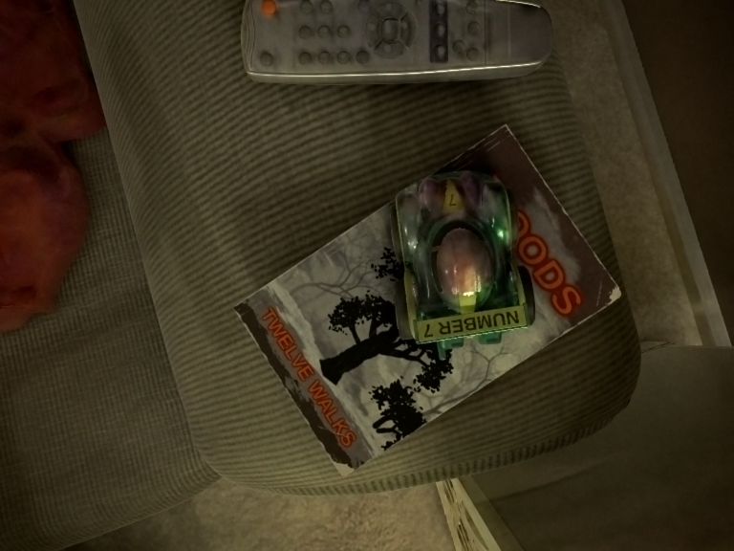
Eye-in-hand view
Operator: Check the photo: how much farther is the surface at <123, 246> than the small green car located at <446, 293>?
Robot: 34.9 centimetres
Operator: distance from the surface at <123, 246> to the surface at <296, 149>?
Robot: 33.9 centimetres
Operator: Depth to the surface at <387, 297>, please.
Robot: 31.5 centimetres
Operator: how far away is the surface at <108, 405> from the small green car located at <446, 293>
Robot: 45.9 centimetres
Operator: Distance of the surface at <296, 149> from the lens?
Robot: 35.2 centimetres
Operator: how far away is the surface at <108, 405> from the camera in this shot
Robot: 60.2 centimetres
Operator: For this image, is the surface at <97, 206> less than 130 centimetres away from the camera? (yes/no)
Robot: yes
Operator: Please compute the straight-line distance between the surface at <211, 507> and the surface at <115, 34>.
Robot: 79.2 centimetres
